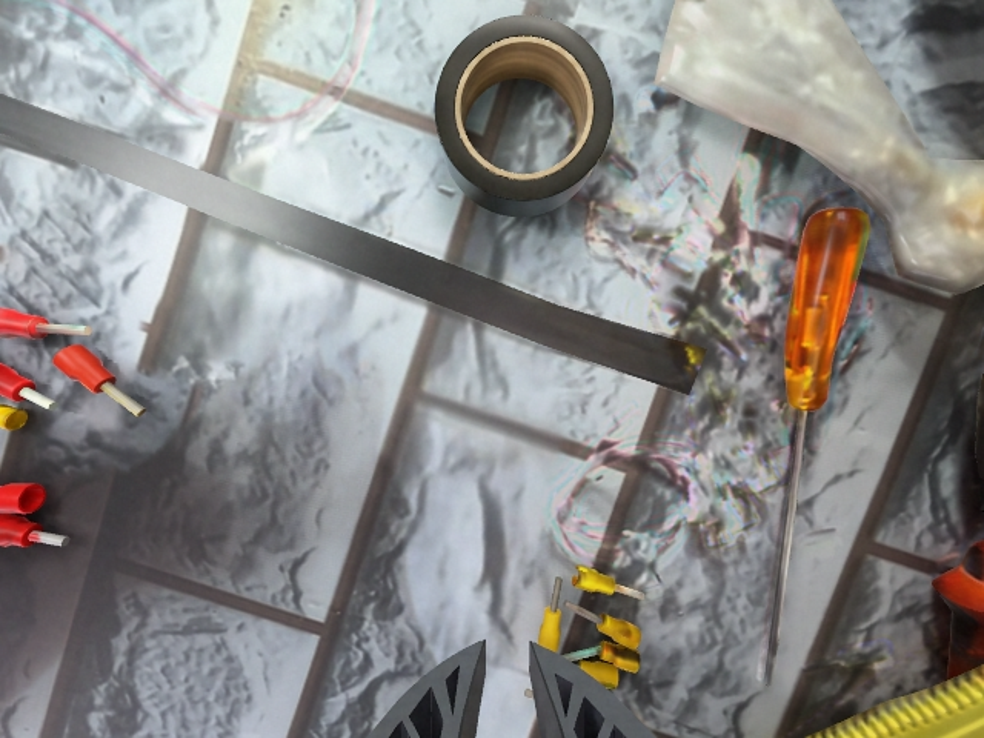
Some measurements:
In the wrist cam view, is the red ferrule at (11, 532) up or down from where the gripper points, and by how much, in centimeters? No need to be exact.
4 cm up

In the wrist cam view, is the black insulating tape roll at (569, 57) up or down from where the gripper points, and by how much, in centimeters? No need to be exact.
20 cm up

In the wrist cam view, is the surface at (771, 0) up or down from where the gripper points, and by how much, in centimeters? No need to be exact.
22 cm up

In the wrist cam view, is the orange screwdriver at (827, 306) up or down from where the gripper points, and by how much, in centimeters? No need to be exact.
12 cm up

In the wrist cam view, is the surface at (312, 199) up or down from where the gripper points, and by how much, in centimeters? No need to be exact.
16 cm up

In the wrist cam view, is the surface at (766, 139) up or down from where the gripper points, and by how much, in centimeters? No need to be exact.
18 cm up

